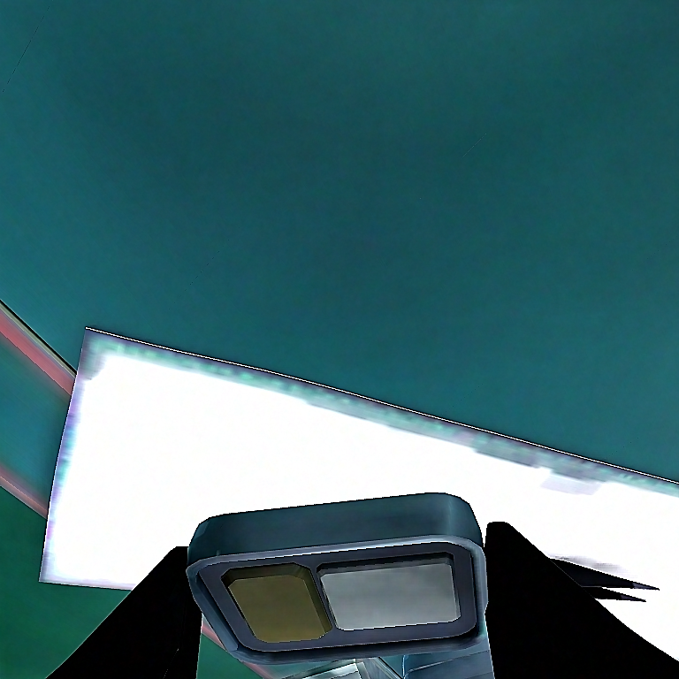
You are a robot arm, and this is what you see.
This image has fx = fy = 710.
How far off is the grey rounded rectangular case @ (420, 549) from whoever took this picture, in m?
0.101
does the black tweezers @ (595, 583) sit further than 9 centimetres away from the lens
Yes
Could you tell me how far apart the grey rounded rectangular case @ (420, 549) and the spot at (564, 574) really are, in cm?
2.1
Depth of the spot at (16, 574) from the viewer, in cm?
21.9
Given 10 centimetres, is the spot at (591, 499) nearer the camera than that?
No
